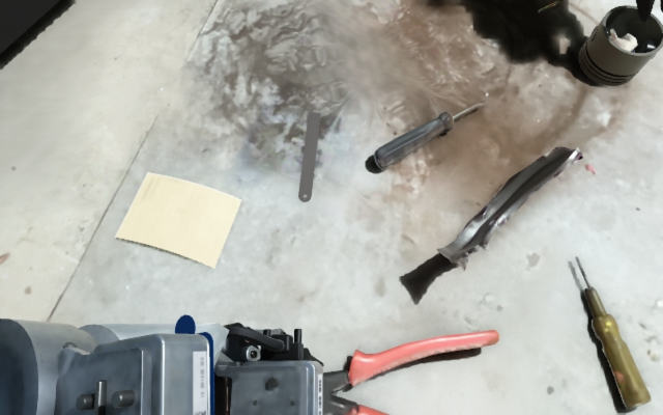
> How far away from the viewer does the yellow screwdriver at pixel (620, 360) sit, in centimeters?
41.1 centimetres.
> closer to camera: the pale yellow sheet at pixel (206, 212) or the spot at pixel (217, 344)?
The spot at pixel (217, 344).
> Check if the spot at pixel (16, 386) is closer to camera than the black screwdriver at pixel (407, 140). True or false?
True.
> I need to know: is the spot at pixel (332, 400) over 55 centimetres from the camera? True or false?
False.
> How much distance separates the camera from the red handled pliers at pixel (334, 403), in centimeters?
39.7 centimetres.
